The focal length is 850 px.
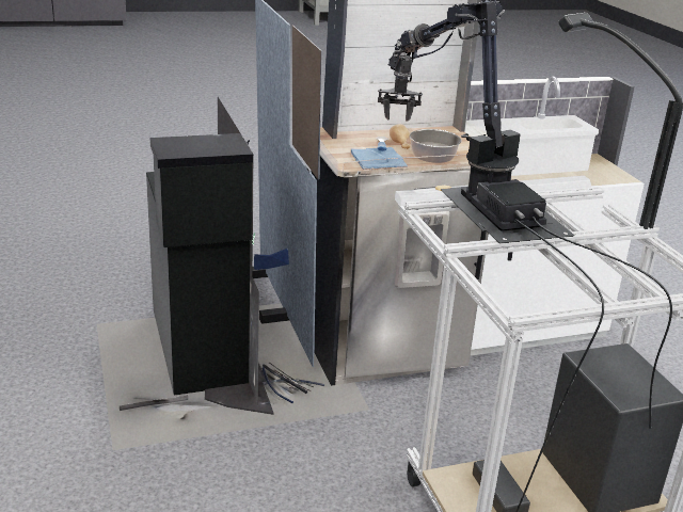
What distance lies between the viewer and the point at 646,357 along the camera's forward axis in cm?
237.0

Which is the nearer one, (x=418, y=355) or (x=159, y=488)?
(x=159, y=488)

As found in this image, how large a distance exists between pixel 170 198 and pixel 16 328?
0.770 meters

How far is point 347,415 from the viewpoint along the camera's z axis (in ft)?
6.794

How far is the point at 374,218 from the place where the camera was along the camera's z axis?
1.962m

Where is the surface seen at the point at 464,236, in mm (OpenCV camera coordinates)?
(295, -47, 2043)

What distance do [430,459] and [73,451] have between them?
791mm

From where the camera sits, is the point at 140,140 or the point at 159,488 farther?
the point at 140,140

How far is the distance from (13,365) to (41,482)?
459mm

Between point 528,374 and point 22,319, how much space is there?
1386 millimetres

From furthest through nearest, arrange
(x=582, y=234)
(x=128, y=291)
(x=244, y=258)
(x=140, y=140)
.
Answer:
(x=140, y=140) > (x=128, y=291) > (x=244, y=258) > (x=582, y=234)

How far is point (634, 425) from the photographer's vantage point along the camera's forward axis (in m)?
1.590

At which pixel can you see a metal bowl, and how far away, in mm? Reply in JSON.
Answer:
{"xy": [447, 146], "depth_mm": 1908}

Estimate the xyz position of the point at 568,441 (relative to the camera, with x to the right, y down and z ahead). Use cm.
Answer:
(46.4, 37.9, 174.1)

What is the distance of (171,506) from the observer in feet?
5.820

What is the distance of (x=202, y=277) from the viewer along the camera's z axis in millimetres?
1976

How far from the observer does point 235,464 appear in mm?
1896

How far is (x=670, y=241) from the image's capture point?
3.056 metres
